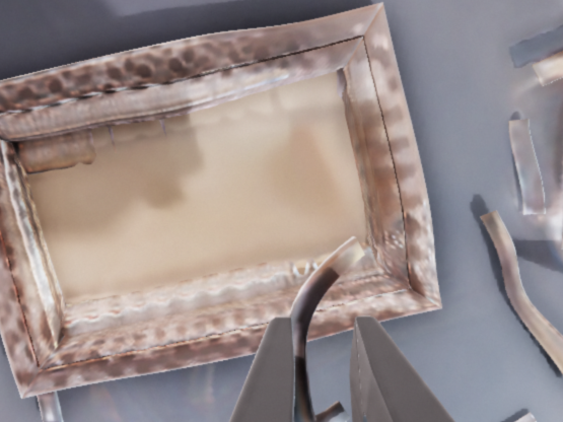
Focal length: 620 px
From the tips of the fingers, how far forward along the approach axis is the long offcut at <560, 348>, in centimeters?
2.7 cm
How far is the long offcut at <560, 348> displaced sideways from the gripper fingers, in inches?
Right: 2.3 in
